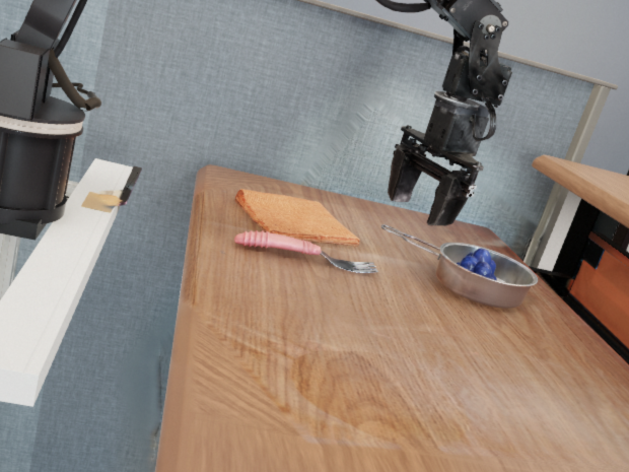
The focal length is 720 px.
### What's the spatial distance between the silver pan seen at (465, 285) and the orange towel seen at (289, 214) (centimetres)? A rough figure will do. Don't use digits.
twenty centimetres

### Range to the surface at (5, 56) (centimetres)? A rough figure will do. Don't use digits.
forty-nine centimetres

### What distance is the fork seen at (240, 240) from the camera at (centimetres)? A rough figure will do. Don't use digits.
sixty-six centimetres

### Find the distance between the silver pan seen at (465, 285) and the camera. (in centimetres) A rough figure will do. Don't use digits.
sixty-eight centimetres

### So is the surface at (488, 386) further from the camera than 34 centimetres, would you say?
yep

### Find the depth of the surface at (370, 267). (in centimetres) A rough figure will do. Don't use digits.
seventy centimetres

